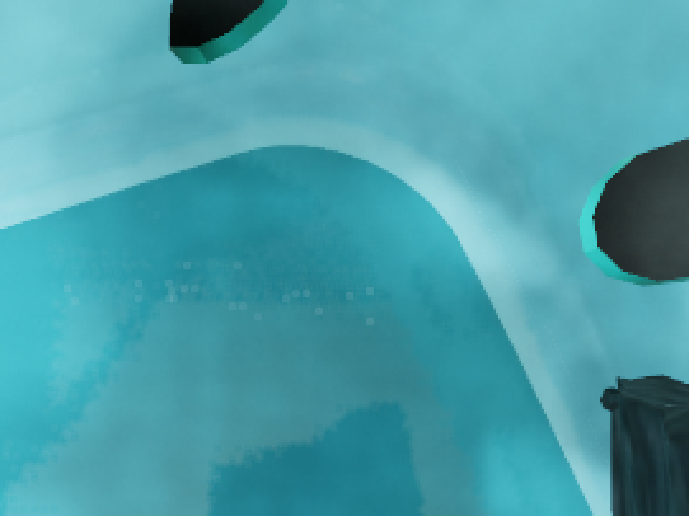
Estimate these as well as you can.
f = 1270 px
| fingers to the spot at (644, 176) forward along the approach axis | 44 millimetres |
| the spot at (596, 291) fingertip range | 44 millimetres |
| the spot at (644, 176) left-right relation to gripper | Right |
